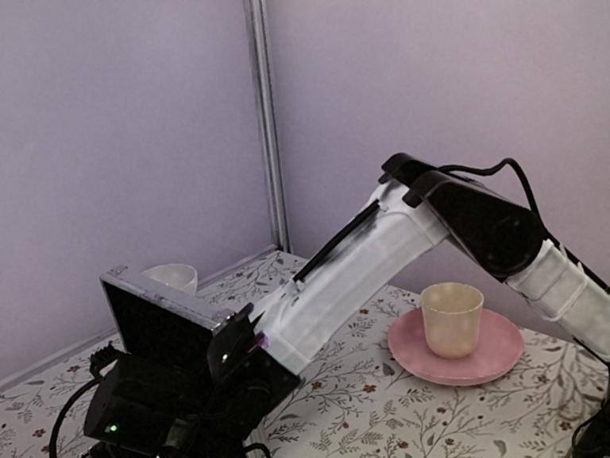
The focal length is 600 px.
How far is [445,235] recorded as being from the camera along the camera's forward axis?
1.638 feet

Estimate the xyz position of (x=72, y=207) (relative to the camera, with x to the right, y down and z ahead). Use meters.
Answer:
(-0.391, -0.037, 1.004)

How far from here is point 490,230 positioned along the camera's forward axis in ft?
1.610

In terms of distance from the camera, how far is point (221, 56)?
3.802 feet

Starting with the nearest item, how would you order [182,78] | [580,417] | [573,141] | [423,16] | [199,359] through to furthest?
[199,359]
[580,417]
[573,141]
[423,16]
[182,78]

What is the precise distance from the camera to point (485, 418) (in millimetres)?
761

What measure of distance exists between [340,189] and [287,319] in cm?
73.5

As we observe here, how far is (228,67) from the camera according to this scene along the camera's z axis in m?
1.177

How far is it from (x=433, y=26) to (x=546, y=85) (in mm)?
203

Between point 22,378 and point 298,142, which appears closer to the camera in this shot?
point 22,378

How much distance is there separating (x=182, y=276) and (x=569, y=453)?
709mm

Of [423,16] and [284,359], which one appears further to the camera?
[423,16]

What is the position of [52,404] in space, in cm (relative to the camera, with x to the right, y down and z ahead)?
(-37.0, 25.6, 87.2)

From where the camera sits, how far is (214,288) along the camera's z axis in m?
1.161

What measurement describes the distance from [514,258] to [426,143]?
539 millimetres

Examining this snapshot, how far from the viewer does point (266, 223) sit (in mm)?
1351

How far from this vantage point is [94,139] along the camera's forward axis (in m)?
1.006
